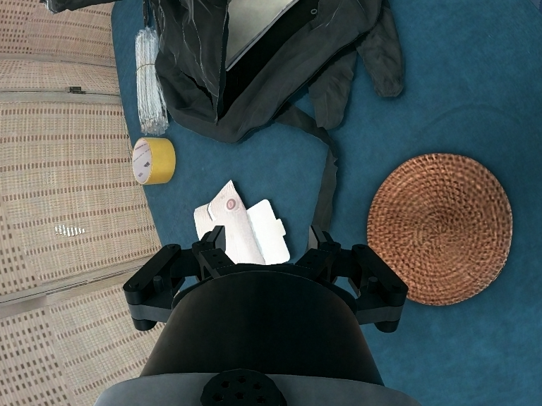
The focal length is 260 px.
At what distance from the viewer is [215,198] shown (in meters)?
0.378

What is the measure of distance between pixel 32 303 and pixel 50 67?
0.789 meters

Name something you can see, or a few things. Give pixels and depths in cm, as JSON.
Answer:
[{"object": "round brown woven placemat", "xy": [453, 248], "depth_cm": 21.0}, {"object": "yellow tape roll", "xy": [147, 153], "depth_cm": 48.1}, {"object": "black backpack", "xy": [288, 59], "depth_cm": 28.2}]

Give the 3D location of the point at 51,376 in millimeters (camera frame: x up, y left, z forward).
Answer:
(-378, 477, 342)

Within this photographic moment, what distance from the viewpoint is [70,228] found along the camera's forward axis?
519 mm

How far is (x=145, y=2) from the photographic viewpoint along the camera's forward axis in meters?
0.463

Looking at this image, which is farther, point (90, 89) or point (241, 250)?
point (90, 89)

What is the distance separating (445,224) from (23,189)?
758 mm

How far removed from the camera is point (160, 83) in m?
0.389

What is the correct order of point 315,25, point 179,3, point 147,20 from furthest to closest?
1. point 147,20
2. point 179,3
3. point 315,25

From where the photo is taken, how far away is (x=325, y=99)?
257 millimetres

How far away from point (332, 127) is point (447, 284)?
0.658 feet

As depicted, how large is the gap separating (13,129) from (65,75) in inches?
13.61

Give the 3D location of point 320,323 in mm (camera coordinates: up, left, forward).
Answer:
(-30, -12, 60)

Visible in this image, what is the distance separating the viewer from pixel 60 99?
18.46 inches

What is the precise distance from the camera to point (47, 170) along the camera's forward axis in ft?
1.525

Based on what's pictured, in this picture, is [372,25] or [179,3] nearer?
[372,25]

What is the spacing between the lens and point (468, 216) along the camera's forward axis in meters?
0.199
